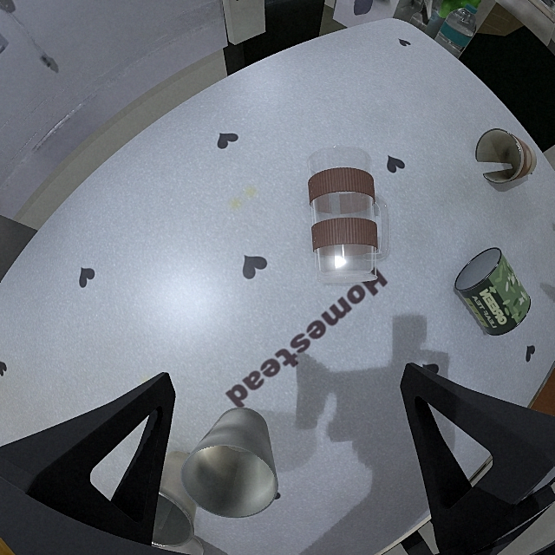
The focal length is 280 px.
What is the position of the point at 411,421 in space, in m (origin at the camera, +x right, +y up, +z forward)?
(0.055, -0.058, 0.093)

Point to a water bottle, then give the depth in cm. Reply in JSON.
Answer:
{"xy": [453, 42], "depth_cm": 81.3}

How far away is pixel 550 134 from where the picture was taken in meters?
0.77

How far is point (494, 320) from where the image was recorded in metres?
0.24

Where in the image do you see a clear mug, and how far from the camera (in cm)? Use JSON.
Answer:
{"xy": [355, 238], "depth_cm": 23.6}

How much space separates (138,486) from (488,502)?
4.42 inches

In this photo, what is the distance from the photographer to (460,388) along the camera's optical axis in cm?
7.0

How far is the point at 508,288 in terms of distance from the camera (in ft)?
0.74

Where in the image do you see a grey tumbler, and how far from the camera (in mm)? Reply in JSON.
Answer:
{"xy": [231, 478], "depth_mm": 212}

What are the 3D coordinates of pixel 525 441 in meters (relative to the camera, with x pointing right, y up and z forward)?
(0.056, -0.037, 0.036)

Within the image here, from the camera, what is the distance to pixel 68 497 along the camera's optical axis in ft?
0.12

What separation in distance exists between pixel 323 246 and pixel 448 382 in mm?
186

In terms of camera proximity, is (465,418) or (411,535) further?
(411,535)

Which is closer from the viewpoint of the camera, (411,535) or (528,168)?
(528,168)

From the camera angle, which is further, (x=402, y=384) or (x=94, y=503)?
(x=402, y=384)

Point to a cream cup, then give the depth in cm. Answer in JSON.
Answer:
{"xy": [507, 149], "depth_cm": 31.5}

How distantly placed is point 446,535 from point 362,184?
261mm

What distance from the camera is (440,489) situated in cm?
6.5

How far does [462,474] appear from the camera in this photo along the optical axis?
6.7cm

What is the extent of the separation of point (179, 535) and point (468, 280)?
41.2cm

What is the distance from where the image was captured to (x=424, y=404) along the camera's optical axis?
9.1 cm

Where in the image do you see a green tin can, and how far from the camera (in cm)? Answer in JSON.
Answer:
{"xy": [491, 291], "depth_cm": 23.3}
